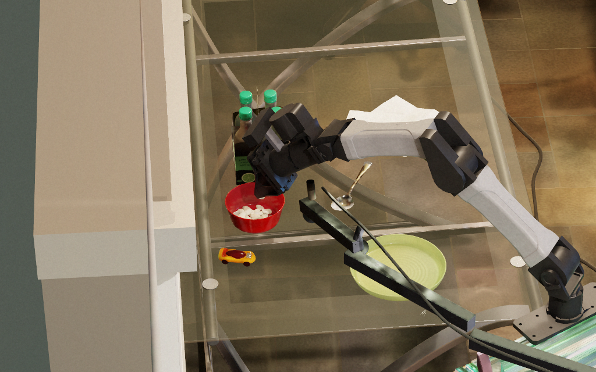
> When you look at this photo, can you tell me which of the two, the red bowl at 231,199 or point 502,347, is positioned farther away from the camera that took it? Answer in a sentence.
Depth comparison of the red bowl at 231,199 and point 502,347: the farther is the red bowl at 231,199.
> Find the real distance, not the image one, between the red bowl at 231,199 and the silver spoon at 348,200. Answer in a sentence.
The straight-line distance between the red bowl at 231,199 and the silver spoon at 348,200 is 0.24 m.
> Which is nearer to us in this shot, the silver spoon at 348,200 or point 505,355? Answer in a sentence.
Depth-wise, of the silver spoon at 348,200 and point 505,355, the nearer is point 505,355.
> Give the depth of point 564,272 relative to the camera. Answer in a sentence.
From the viewpoint of this photo, point 564,272 is 4.06 m away.
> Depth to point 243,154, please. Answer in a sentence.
The distance from the camera to point 243,154 comes out to 4.44 m.
